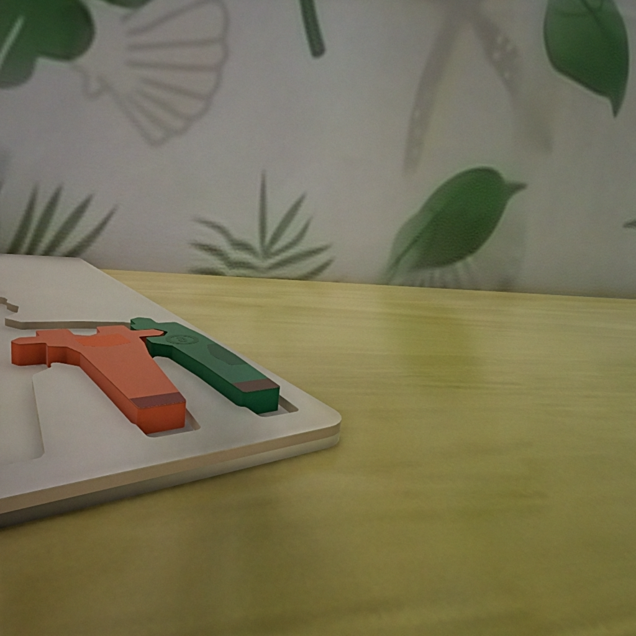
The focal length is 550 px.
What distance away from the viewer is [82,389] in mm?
149

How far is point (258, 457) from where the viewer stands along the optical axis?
0.131 metres

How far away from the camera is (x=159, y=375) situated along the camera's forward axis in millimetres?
153

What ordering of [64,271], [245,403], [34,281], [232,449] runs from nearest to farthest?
[232,449], [245,403], [34,281], [64,271]

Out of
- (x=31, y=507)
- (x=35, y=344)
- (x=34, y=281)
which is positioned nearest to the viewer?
(x=31, y=507)

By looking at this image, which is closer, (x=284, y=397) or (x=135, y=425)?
(x=135, y=425)

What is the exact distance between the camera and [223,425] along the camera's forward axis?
0.447 feet

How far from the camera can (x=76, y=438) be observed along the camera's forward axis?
0.401ft

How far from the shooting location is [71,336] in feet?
0.588

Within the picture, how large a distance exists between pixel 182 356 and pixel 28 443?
58mm

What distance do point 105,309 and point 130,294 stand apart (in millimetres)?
34

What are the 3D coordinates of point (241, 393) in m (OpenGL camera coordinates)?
(-0.020, -0.020, -0.148)

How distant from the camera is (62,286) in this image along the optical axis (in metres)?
0.266

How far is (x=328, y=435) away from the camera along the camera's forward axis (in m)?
0.143

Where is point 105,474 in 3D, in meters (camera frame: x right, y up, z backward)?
(-0.042, -0.031, -0.109)

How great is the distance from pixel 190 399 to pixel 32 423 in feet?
0.125

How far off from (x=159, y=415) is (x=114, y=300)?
131 mm

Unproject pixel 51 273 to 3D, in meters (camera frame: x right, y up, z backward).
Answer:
(-0.141, 0.023, -0.293)

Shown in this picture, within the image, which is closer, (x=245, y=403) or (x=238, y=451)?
(x=238, y=451)

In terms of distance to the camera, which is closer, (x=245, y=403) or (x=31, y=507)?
(x=31, y=507)

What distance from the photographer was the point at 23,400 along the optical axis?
145 millimetres

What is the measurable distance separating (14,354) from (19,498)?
0.081 metres

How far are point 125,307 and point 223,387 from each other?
0.102 meters
